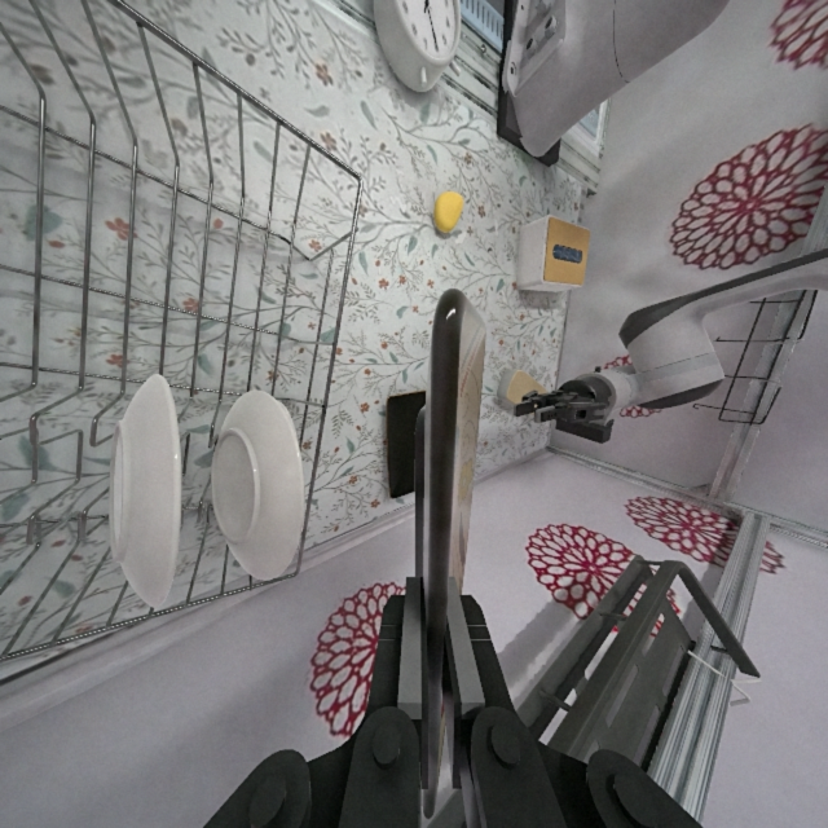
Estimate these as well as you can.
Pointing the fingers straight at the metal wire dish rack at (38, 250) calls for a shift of thirty-one centimetres left and nineteen centimetres up.
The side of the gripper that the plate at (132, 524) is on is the left.
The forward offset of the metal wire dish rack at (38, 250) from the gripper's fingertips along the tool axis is thirteen centimetres.
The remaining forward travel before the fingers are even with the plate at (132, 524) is eight centimetres.
